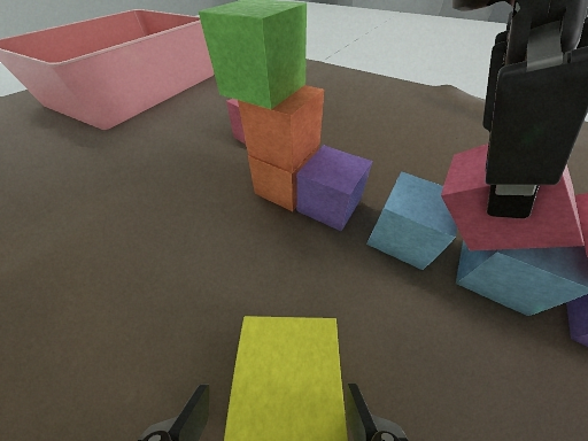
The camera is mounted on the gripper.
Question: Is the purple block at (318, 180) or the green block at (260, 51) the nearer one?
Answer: the green block

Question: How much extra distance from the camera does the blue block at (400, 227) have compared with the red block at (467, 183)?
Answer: 4.7 centimetres

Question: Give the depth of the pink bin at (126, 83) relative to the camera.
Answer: 41.5 centimetres

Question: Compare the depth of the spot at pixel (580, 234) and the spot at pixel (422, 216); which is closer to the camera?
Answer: the spot at pixel (580, 234)

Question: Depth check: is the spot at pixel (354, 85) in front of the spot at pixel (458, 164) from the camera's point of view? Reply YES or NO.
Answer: NO

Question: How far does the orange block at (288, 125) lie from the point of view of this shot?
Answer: 20.5 centimetres

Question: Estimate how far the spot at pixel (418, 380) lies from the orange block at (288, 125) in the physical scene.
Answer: 23.6 centimetres

